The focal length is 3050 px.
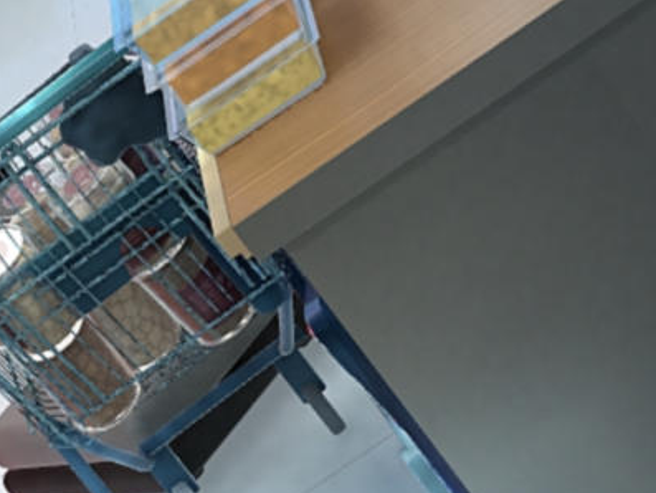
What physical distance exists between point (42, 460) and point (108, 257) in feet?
3.40

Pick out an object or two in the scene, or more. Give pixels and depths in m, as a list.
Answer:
- wire shopping cart (86,121): 3.924 m

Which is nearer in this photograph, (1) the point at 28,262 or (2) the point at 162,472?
(1) the point at 28,262

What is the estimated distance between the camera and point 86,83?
12.545 ft

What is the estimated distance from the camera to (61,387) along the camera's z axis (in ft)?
13.60

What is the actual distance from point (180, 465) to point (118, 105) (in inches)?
38.22

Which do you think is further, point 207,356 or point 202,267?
point 207,356

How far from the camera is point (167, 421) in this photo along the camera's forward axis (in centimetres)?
485.9

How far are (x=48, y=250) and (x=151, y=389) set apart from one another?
2.877 feet

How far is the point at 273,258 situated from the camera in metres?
4.31

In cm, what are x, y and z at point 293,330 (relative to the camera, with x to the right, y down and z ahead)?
(-5.2, 12.5, 458.4)

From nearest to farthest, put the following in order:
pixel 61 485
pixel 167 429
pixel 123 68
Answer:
pixel 123 68, pixel 167 429, pixel 61 485

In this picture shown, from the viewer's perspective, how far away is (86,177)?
4.09 meters

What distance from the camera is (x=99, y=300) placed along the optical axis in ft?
13.58

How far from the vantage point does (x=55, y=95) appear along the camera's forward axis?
3809mm

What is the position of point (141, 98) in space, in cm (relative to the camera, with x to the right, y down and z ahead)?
(-24.2, -19.2, 394.7)

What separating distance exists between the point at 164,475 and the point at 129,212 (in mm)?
807

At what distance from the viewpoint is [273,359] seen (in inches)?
184.82
